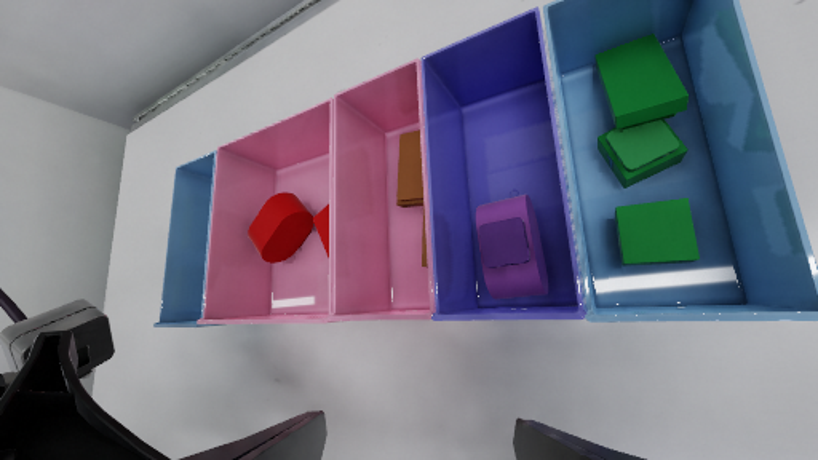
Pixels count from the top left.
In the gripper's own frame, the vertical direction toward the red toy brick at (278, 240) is down.
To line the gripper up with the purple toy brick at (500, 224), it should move 5.1 centimetres right and 2.5 centimetres up.
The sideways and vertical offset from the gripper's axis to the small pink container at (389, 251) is 2.0 centimetres left and 2.8 centimetres down.
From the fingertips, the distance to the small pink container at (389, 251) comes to 18.5 centimetres.
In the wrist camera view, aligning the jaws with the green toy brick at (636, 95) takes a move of 12.2 centimetres right and 9.6 centimetres up.
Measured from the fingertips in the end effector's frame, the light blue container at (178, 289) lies 24.2 centimetres left, 8.8 centimetres down and 21.8 centimetres forward.
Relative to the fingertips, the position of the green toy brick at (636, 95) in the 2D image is higher.
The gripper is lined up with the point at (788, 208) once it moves 13.8 centimetres right and 5.6 centimetres up.
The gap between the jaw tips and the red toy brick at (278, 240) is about 24.5 centimetres.
